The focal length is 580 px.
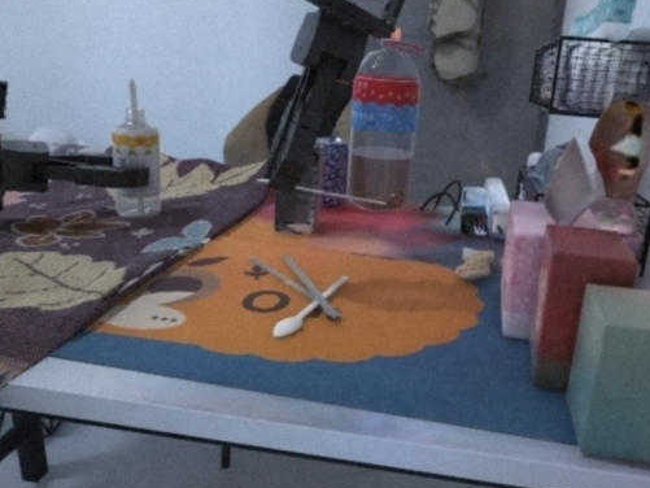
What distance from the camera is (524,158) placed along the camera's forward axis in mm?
2166

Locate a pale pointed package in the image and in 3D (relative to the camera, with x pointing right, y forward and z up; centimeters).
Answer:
[580,174], at (25.3, 54.9, 6.9)

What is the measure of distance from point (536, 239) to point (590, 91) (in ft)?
0.876

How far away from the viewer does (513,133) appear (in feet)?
7.044

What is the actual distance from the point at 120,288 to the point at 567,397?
451 mm

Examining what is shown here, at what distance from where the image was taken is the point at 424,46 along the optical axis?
2132 millimetres

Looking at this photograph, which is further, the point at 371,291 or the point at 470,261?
the point at 470,261

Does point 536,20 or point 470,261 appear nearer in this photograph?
point 470,261

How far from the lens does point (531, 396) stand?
47.5 cm

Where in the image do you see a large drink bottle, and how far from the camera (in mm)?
[373,112], 910 mm

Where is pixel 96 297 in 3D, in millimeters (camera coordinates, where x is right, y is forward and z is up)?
(-226, 606, -54)

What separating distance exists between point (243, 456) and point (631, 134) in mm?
1228

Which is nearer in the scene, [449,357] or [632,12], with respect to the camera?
[449,357]

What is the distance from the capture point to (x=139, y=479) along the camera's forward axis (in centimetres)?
142.5

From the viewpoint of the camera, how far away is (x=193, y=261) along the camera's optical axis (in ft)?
2.449

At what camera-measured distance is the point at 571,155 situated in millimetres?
582

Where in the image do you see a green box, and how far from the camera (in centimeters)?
(616, 367), 38.0 centimeters

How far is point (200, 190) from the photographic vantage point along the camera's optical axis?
104.5cm

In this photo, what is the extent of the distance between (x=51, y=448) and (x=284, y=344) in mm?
1240

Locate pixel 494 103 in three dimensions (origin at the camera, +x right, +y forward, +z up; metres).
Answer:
(0.645, 2.130, 0.534)

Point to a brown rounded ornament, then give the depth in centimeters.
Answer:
(613, 156), 62.9 centimeters
